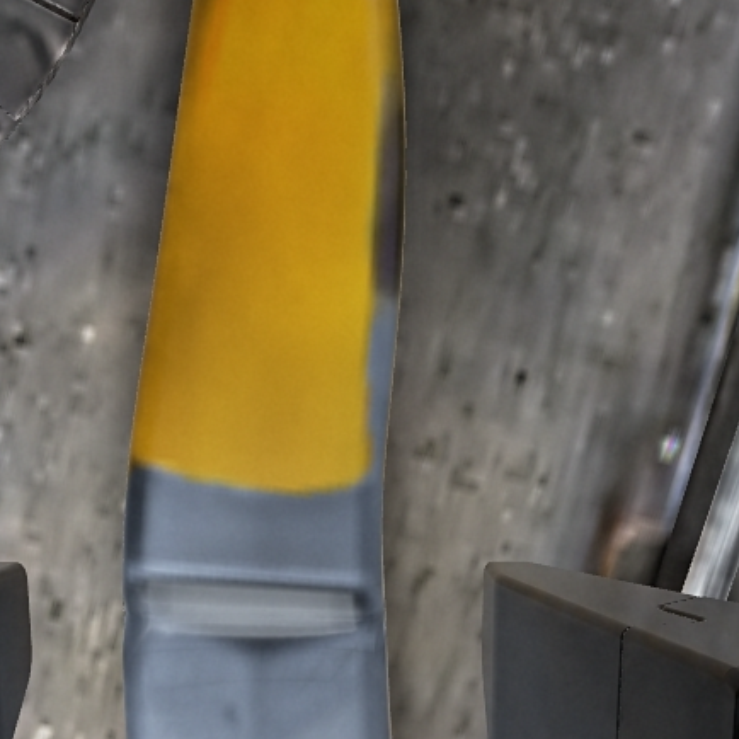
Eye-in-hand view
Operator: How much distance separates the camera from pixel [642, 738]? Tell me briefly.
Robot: 10.0 centimeters.
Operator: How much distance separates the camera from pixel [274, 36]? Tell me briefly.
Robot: 14.9 centimeters.
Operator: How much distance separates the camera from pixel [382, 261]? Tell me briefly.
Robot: 15.4 centimeters.
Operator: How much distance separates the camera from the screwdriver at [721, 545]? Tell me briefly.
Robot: 16.8 centimeters.
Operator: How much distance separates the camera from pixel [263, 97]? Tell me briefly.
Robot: 15.0 centimeters.
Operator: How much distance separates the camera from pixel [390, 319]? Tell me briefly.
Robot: 15.6 centimeters.
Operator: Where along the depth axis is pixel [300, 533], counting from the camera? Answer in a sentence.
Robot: It's 16.0 centimeters away.
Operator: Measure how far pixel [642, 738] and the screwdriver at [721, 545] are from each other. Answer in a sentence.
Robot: I get 7.0 centimeters.
